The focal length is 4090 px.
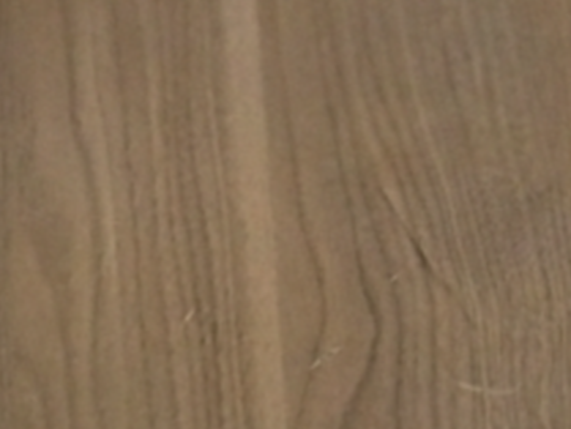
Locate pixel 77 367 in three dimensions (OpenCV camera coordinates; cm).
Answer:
(-7.2, 5.3, 141.6)

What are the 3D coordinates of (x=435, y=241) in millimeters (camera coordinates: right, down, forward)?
(53, 10, 1446)

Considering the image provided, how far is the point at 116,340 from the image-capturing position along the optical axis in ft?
4.672

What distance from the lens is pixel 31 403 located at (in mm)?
1406

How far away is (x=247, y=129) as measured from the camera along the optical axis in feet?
4.908

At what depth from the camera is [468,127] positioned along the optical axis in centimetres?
148.7

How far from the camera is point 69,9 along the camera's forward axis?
1552 mm

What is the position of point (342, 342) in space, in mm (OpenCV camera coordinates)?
(20, 44, 1414)

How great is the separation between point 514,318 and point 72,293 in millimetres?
157

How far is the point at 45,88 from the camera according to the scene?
1.521 m

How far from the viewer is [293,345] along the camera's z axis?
141.5 cm

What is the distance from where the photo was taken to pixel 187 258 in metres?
1.450

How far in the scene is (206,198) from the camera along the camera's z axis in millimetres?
1472
